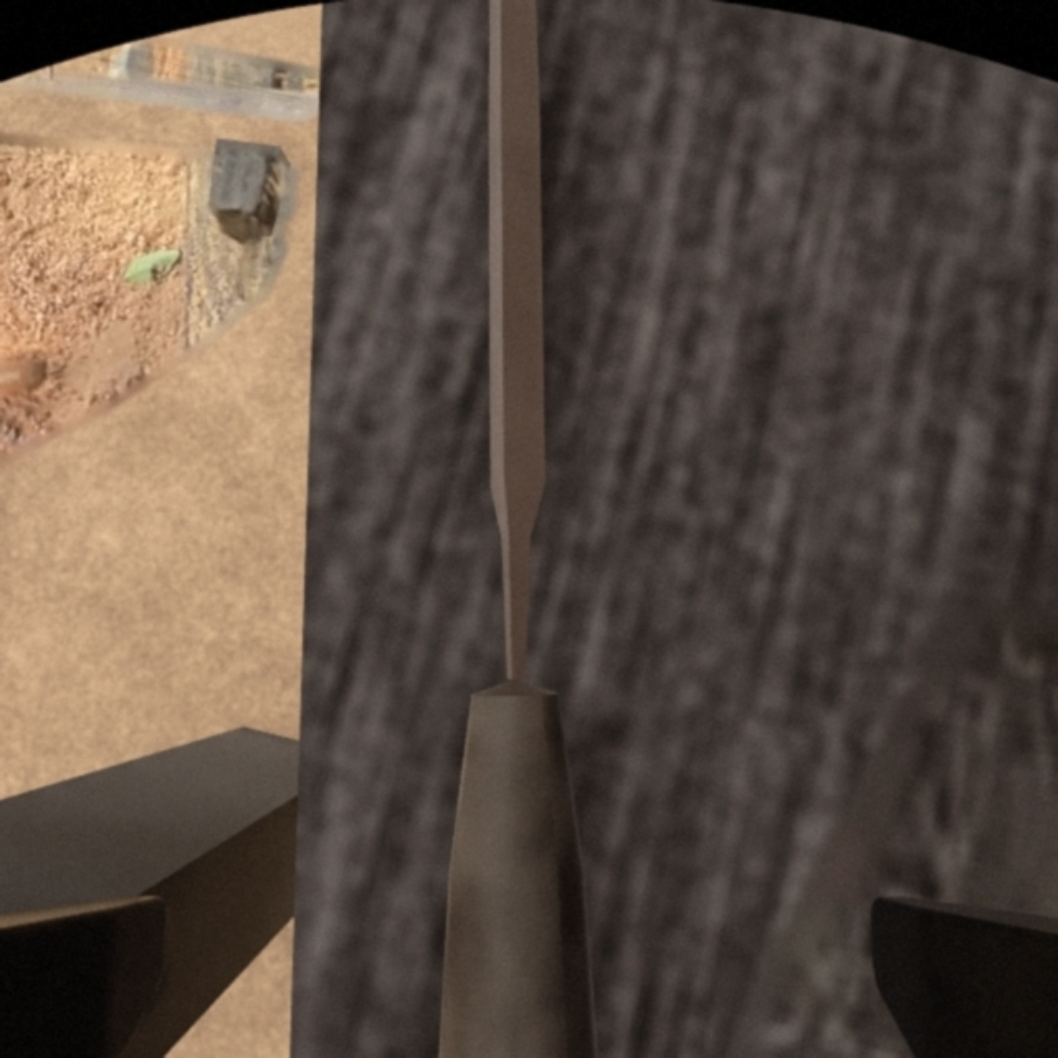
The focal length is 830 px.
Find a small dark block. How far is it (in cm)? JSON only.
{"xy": [252, 210], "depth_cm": 100.2}
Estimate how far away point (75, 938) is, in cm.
8.4
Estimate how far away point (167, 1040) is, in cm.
54.7
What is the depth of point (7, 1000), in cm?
7.5
